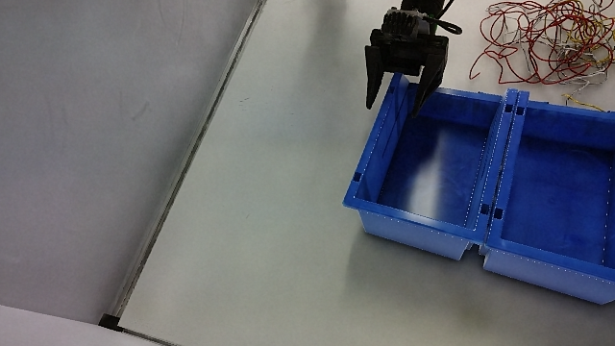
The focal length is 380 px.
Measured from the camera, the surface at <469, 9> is 689 mm away.
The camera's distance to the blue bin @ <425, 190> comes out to 537 mm.
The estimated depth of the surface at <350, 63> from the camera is 690 mm.
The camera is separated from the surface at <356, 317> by 479 mm.
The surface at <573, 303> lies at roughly 435 mm from the camera.
